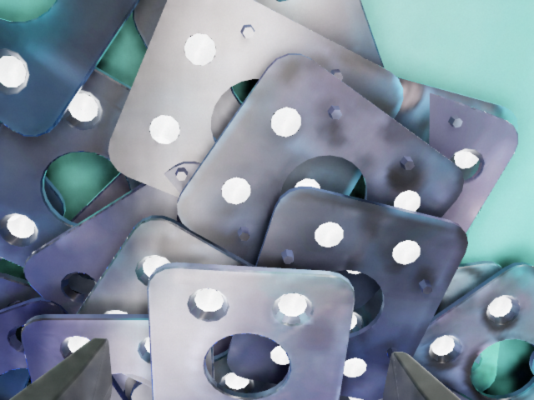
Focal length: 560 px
Quick check: fingertips to the spot at pixel 53,190, along the approach axis, how far? Use a full sentence.
Answer: Looking down the gripper's axis, the fingertips are behind the spot at pixel 53,190 by 3.4 cm.
How far does the TCP still need to travel forward to reach the level of the spot at pixel 193,339? Use a full sentence.
Answer: Counting only the direction the gripper points, the spot at pixel 193,339 is ahead of the jaw tips by 1.2 cm.
In the gripper's frame of reference, is the spot at pixel 147,373 up or down from the jaws' axis, and how much? Use a full sentence.
Answer: According to the wrist camera, the spot at pixel 147,373 sits relative to the claw's center line at 1.8 cm down.
